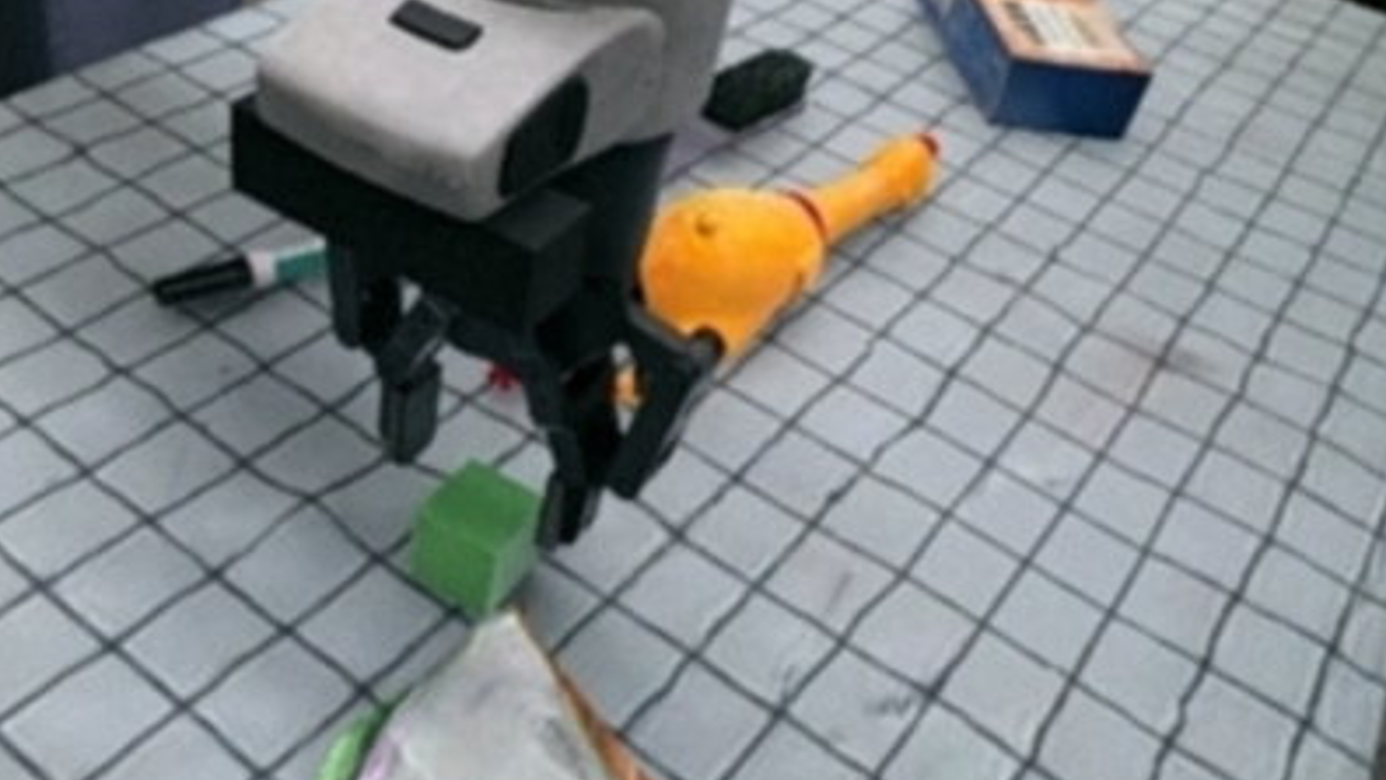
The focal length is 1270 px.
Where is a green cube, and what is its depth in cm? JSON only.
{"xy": [460, 536], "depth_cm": 45.5}
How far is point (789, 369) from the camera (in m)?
0.611
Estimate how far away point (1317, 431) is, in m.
0.629
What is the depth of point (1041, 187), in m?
0.778
